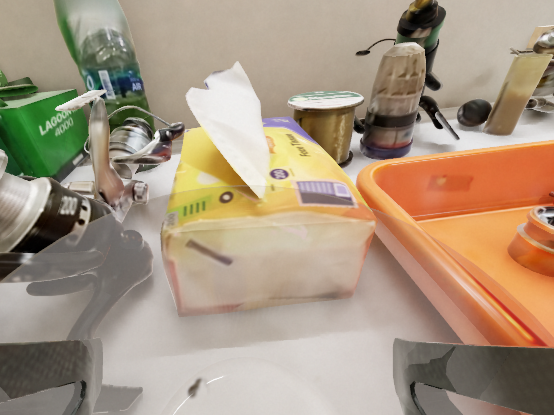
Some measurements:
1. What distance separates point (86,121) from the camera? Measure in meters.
0.361
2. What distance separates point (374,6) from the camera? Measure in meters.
0.394
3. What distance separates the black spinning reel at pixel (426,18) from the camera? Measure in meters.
0.271
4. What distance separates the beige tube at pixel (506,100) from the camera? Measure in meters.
0.352
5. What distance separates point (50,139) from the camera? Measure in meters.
0.278
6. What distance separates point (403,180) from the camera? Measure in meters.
0.209
